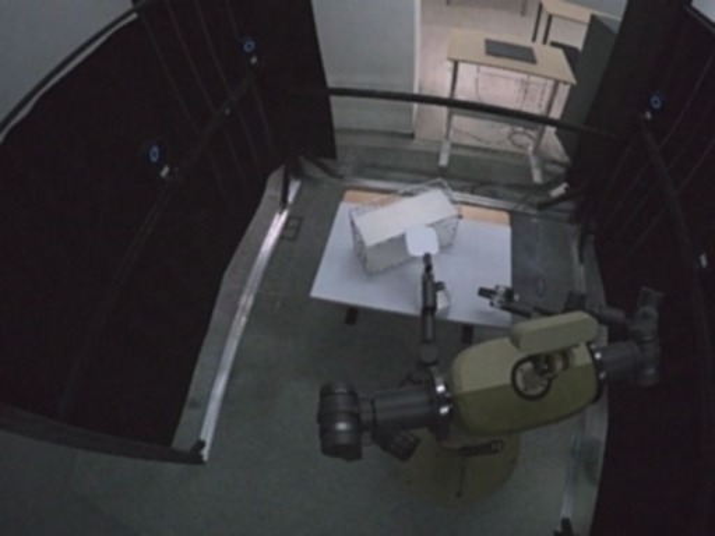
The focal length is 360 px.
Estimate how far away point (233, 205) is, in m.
2.053
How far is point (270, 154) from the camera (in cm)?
224.2
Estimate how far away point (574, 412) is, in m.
0.591
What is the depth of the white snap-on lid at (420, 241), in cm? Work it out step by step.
True size ≈ 11.5 cm
Edge pixels: (404, 241), (437, 241)
Size in pixels = 437 - 404 = 33 px
Depth = focal length × true size / size in pixels = 360 × 11.5 / 33 = 125.5 cm
